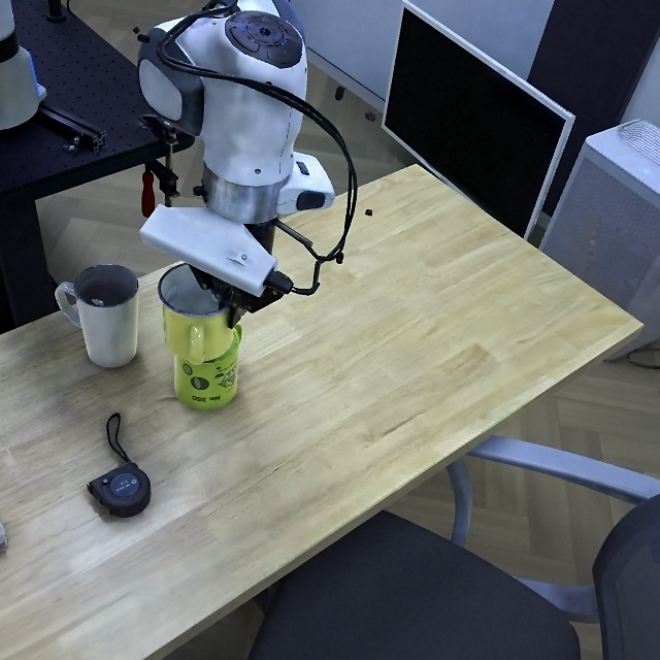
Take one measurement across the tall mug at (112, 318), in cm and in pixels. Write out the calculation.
Real size ≈ 13.9 cm
Edges: (85, 269), (133, 356)
Apparent size = sqrt((133 - 85)^2 + (356 - 269)^2) = 99 px
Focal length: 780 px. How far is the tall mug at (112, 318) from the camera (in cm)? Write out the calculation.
Distance from the camera = focal length * real size / apparent size = 780 * 13.9 / 99 = 109.5 cm
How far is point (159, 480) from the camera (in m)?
0.971
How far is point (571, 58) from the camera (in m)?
2.188
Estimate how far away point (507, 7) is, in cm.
230.0
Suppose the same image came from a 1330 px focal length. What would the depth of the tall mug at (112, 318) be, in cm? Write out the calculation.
Distance from the camera = focal length * real size / apparent size = 1330 * 13.9 / 99 = 186.7 cm
